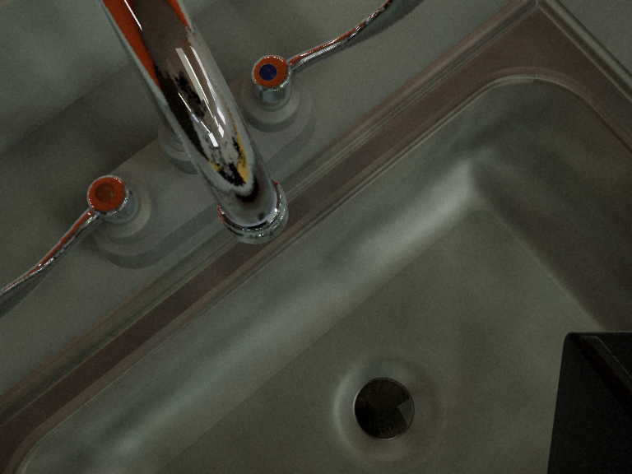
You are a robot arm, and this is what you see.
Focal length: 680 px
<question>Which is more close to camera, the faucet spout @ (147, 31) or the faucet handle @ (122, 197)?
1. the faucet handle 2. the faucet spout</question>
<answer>2</answer>
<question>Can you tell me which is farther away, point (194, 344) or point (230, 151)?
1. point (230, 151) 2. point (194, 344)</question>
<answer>2</answer>
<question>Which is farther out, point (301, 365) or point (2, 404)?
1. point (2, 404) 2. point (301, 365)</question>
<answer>2</answer>
